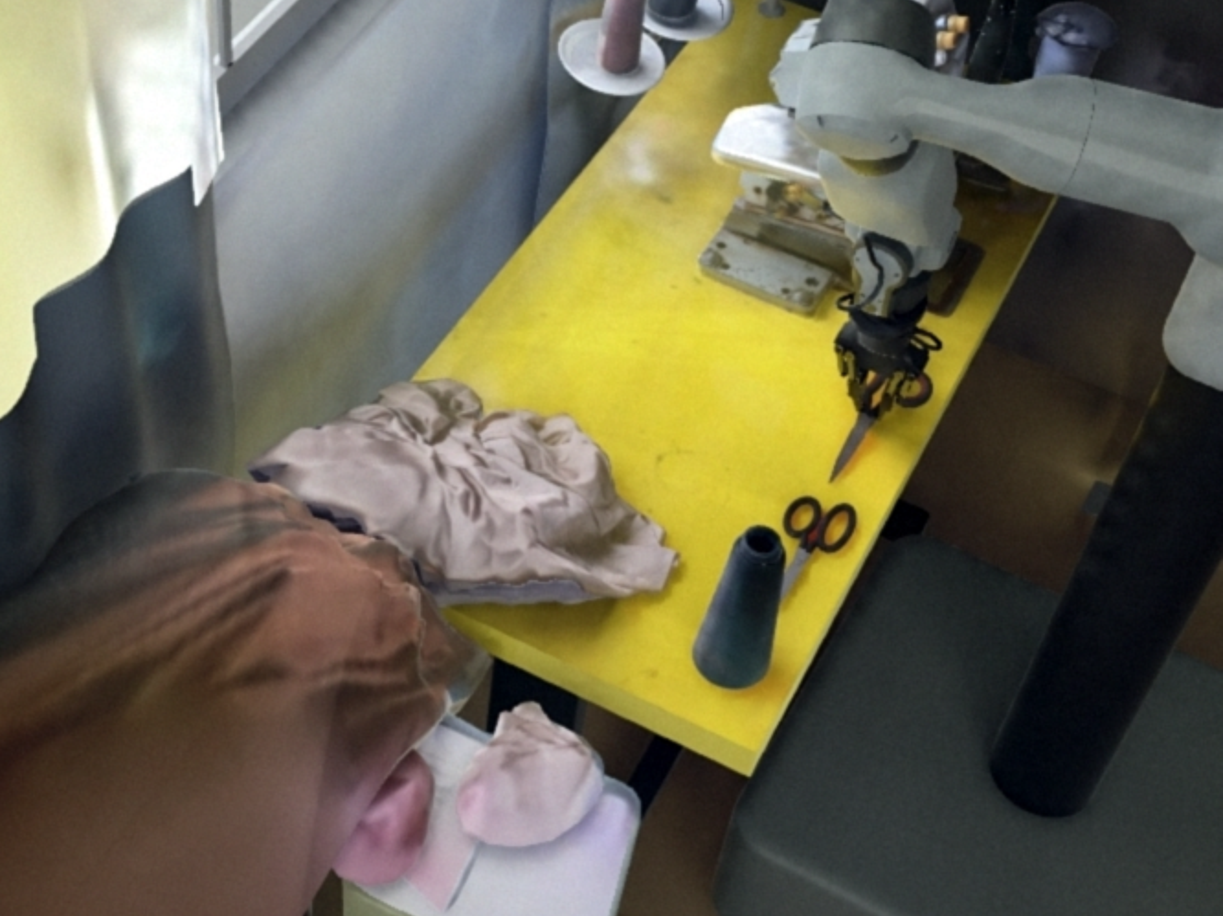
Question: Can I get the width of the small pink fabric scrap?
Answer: roughly 0.4 feet

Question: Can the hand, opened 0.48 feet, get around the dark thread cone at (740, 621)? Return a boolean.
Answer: true

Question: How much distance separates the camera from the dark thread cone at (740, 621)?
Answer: roughly 5.6 feet

